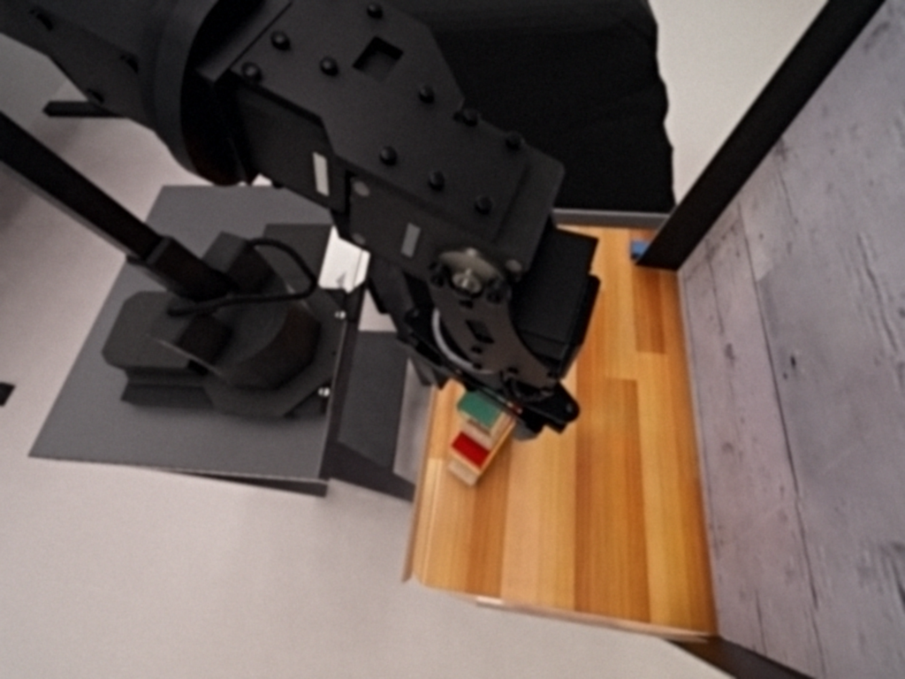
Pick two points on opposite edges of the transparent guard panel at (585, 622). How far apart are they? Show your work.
Physical size ≈ 16.6 cm
Endpoints: (476, 604), (696, 641)
Apparent size = √((696 - 476)² + (641 - 604)²) = 223 px
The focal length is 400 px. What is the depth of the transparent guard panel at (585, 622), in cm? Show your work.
Depth = focal length × physical size / apparent size = 400 × 16.6 / 223 = 29.8 cm
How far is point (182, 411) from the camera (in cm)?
41.7
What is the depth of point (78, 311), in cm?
137.8
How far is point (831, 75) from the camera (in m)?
0.255
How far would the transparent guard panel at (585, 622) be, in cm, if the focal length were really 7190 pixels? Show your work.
Depth = focal length × physical size / apparent size = 7190 × 16.6 / 223 = 535.2 cm
